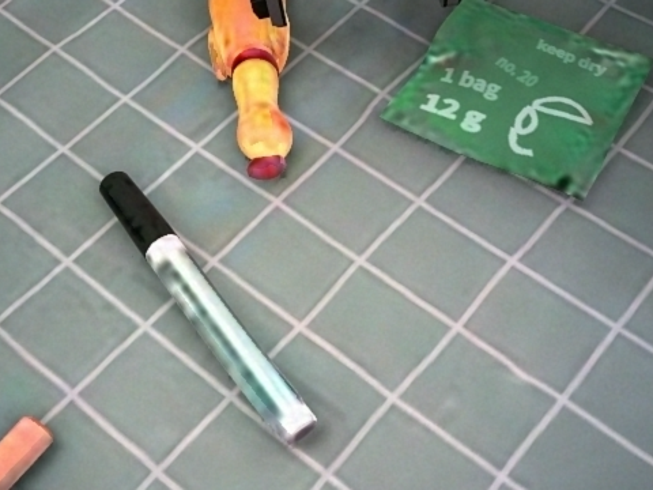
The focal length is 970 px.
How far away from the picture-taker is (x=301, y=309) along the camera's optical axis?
1.259 ft

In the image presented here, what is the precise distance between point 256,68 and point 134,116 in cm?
6.3

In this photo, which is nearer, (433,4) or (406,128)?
(406,128)

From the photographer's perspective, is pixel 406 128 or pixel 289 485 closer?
pixel 289 485

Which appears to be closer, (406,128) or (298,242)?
(298,242)

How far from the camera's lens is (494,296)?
386mm

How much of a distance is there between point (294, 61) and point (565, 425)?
211 mm

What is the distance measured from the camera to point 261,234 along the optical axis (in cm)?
40.4

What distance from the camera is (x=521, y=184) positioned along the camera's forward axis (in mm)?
416

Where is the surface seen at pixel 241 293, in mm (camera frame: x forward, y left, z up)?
(389, 34, -19)

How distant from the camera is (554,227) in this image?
404 mm

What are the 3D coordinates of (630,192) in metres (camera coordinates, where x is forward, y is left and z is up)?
(0.413, -0.128, 0.022)

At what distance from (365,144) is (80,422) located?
0.171 metres

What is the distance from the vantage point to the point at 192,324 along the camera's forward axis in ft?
1.221

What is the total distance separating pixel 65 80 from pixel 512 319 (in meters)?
0.235

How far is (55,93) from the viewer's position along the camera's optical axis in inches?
17.78

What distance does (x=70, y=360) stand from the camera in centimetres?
37.3

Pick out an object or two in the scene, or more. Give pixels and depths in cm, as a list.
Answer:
- yellow rubber chicken [238,37]: 43.0 cm
- wooden stick [12,467]: 33.6 cm
- green packet [527,125]: 42.3 cm
